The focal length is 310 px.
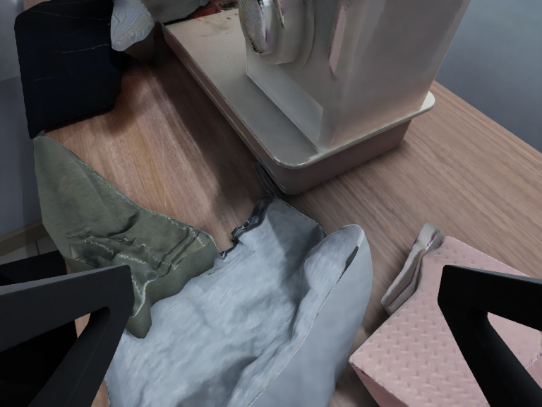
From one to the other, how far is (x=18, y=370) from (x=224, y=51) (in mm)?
534

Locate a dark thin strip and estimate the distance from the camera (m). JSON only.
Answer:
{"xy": [263, 176], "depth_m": 0.306}

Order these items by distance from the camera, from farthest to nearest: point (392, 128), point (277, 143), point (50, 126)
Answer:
point (50, 126) > point (392, 128) > point (277, 143)

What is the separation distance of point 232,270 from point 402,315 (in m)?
0.12

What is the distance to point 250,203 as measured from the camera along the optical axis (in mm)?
291

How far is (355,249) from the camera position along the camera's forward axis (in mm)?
194

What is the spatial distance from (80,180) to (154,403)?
0.666 ft

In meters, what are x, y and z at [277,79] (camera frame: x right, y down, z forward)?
(0.006, -0.105, 0.263)

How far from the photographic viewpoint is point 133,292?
0.10 m

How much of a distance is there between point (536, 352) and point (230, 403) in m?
0.18

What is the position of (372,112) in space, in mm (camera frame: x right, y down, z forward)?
(79, -71, 242)

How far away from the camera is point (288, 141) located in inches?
10.07

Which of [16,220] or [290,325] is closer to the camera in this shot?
[290,325]

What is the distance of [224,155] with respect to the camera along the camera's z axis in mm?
328

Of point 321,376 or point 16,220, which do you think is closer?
point 321,376

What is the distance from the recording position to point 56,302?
0.07m

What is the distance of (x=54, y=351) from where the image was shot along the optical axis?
63.3cm

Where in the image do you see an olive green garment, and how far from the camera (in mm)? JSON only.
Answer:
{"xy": [84, 200], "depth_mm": 269}

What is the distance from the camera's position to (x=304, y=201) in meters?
0.29

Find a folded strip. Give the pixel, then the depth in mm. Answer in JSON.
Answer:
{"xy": [393, 295], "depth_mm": 205}
